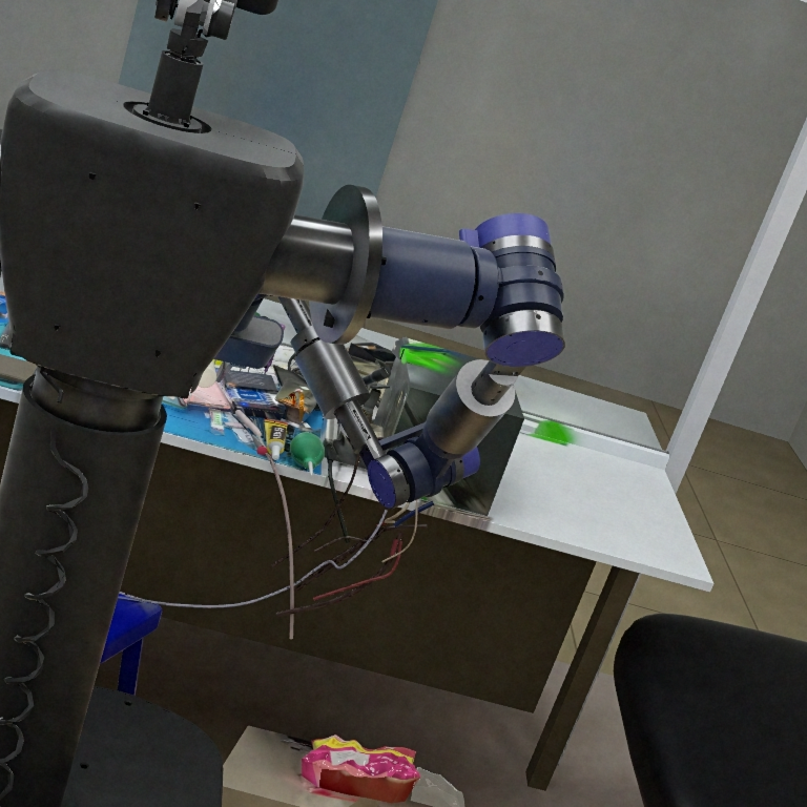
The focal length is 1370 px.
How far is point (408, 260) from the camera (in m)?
1.485
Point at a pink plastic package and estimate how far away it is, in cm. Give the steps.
Location: (395, 781)
Edges: (303, 757), (418, 779)
Span in the image = sqrt((418 - 303)**2 + (779 - 757)**2) = 117 px
Actual span ~ 18.8 cm
Distance = focal length * actual span / span in the image = 1370 * 18.8 / 117 = 220.1 cm
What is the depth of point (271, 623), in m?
2.975
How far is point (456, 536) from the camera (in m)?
2.914
